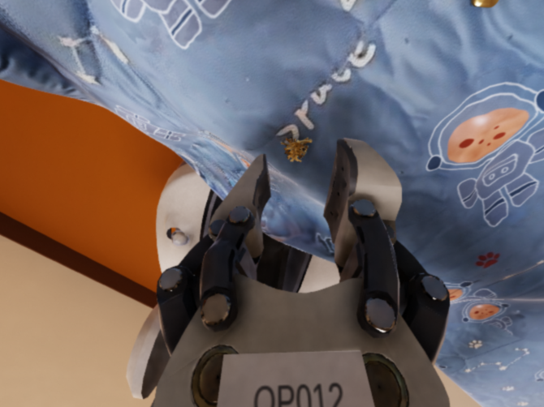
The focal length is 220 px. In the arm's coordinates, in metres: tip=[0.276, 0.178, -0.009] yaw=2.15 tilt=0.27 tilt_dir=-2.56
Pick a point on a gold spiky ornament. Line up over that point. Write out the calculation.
Gold spiky ornament: pixel (292, 147)
Where the gripper would land: (298, 144)
Offset right in the image ≈ -0.004 m
Offset up in the image ≈ -0.001 m
Image right, in the arm's axes = (cos(yaw), sin(yaw)) = (cos(2.15), sin(2.15)) = (-0.547, 0.837)
Image up, in the arm's axes = (-sin(yaw), cos(yaw)) = (-0.837, -0.547)
Move = offset right × image right + offset up × image up = -0.004 × (-0.547, 0.837) + (-0.001) × (-0.837, -0.547) = (0.003, -0.003) m
Goal = tip + move = (0.276, 0.178) + (0.003, -0.003) = (0.279, 0.175) m
Length of the move = √(0.003² + (-0.003)²) = 0.004 m
Lined up to begin with (within 0.02 m)? 0.004 < 0.02, so yes
